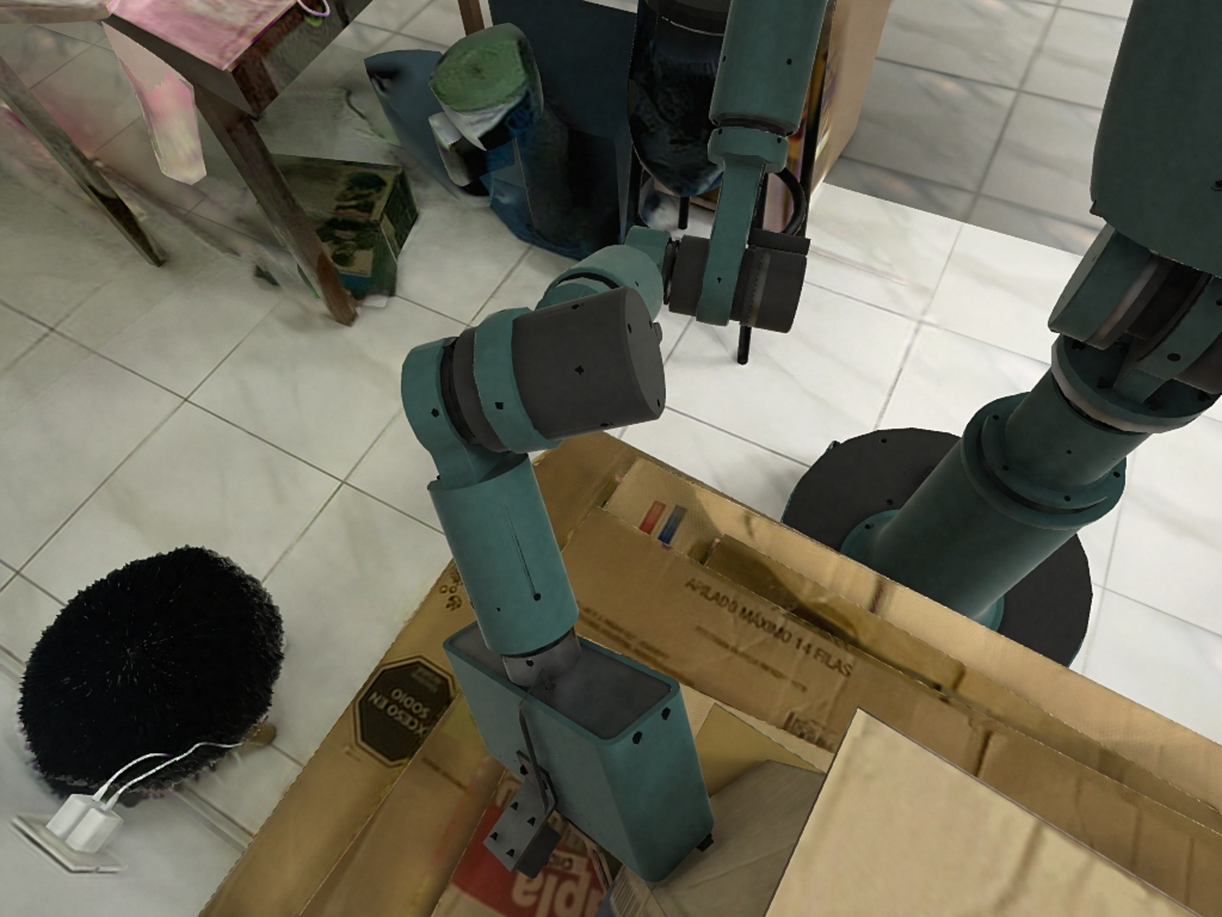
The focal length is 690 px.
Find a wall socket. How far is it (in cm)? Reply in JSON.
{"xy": [66, 856], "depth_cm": 80.0}
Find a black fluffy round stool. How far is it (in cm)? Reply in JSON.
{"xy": [141, 677], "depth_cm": 100.0}
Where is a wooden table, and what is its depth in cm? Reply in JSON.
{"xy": [210, 63], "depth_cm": 103.7}
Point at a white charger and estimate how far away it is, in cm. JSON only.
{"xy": [69, 813], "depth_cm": 84.5}
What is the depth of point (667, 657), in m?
0.490
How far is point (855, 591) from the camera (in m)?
0.551
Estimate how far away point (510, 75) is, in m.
1.475
